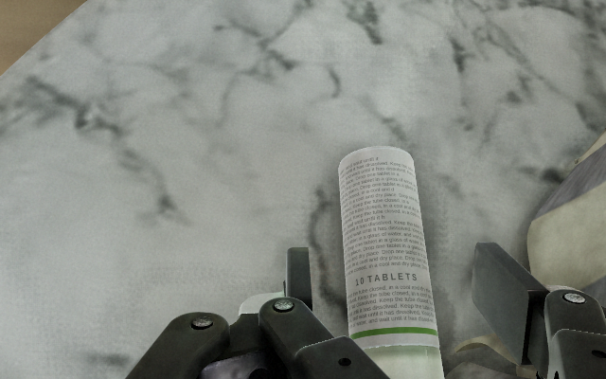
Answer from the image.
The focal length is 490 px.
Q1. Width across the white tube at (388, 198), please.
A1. Approximately 2.8 centimeters.

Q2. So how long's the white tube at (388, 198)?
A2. Roughly 6.9 centimeters.

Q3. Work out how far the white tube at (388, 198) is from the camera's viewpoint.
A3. Its depth is about 17.0 centimeters.

